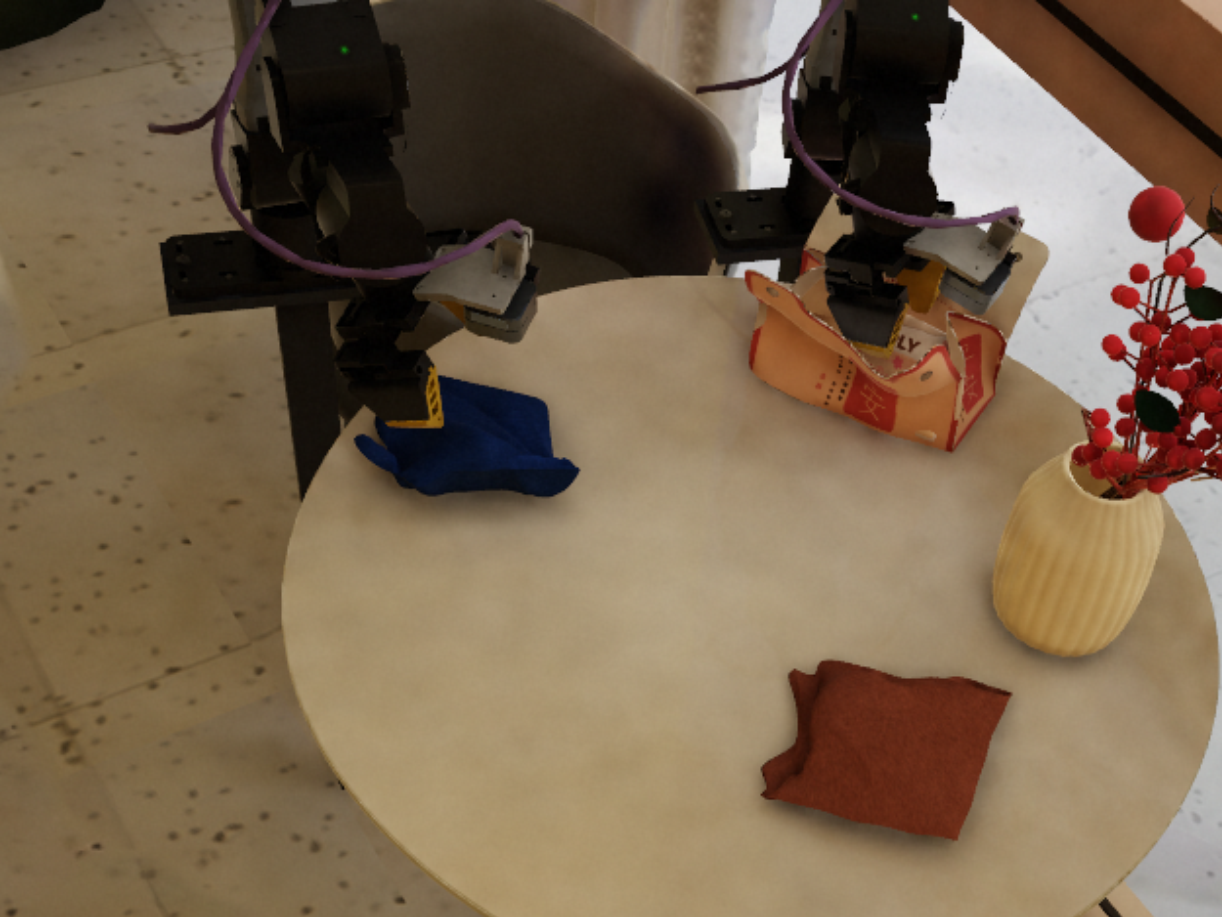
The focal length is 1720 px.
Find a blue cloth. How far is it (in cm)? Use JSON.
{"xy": [476, 417], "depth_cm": 132.6}
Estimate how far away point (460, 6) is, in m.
1.778
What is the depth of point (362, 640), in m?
1.211
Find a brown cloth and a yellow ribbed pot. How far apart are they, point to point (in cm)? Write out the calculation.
Brown cloth: pixel (939, 738), depth: about 118.4 cm
Yellow ribbed pot: pixel (1068, 581), depth: about 121.9 cm
Difference across the image: about 14.3 cm
Depth difference = 121.9 - 118.4 = 3.5 cm
Distance = sqrt(difference across the image^2 + depth difference^2) = sqrt(14.3^2 + 3.5^2) = 14.7 cm
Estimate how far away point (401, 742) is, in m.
1.160
